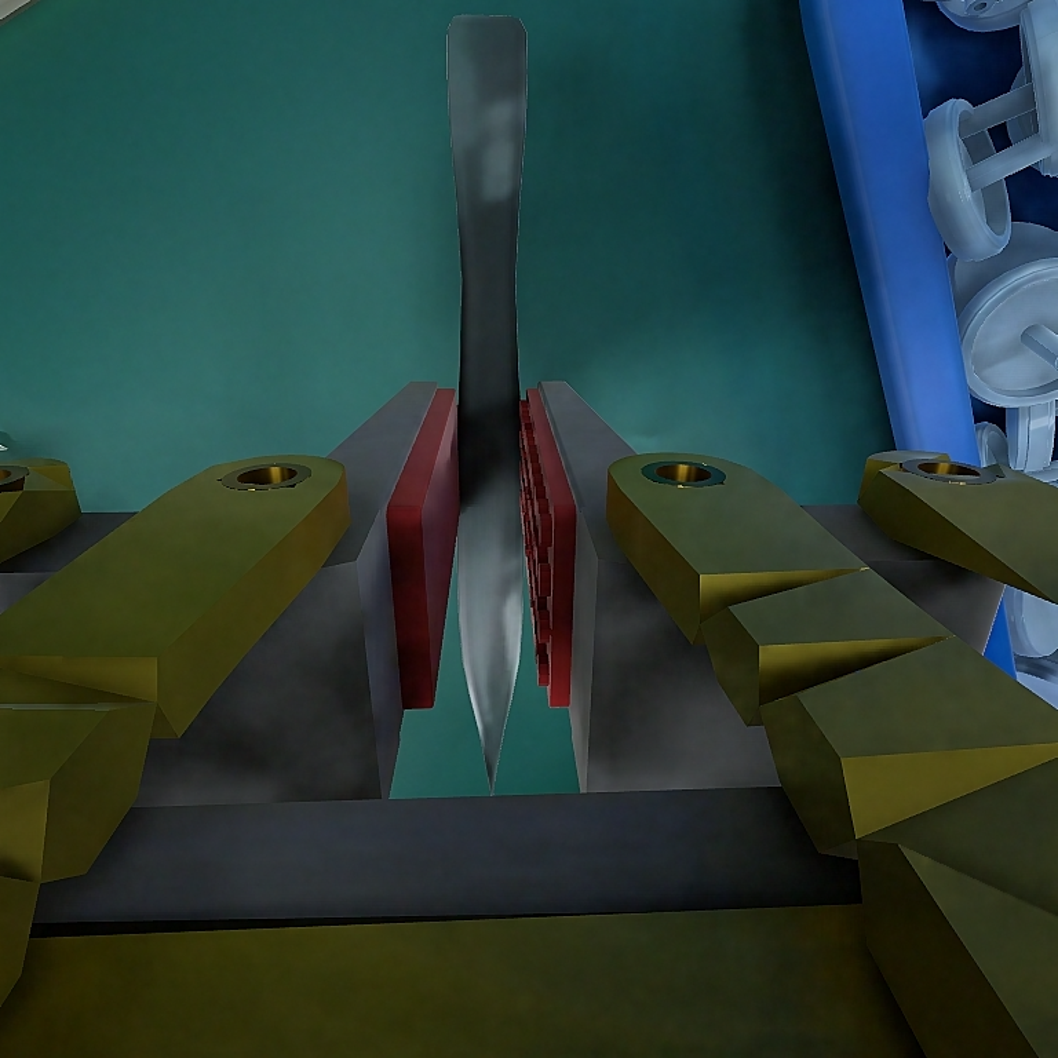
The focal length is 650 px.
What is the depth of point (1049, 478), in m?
0.16
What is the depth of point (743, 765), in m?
0.05
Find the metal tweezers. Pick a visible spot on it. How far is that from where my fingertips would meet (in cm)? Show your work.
Where the fingertips would meet: at (488, 454), depth: about 10.9 cm
Metal tweezers: at (482, 47), depth: about 8.9 cm
Forward = object depth - fingertip depth = 8.9 - 10.9 = -2.0 cm
Right of the fingertips: about 0.0 cm
Down from the fingertips: about -5.3 cm
Total distance = sqrt(forward^2 + right^2 + down^2) = sqrt((-2.0)^2 + 0.0^2 + (-5.3)^2) = 5.7 cm
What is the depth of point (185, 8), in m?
0.14
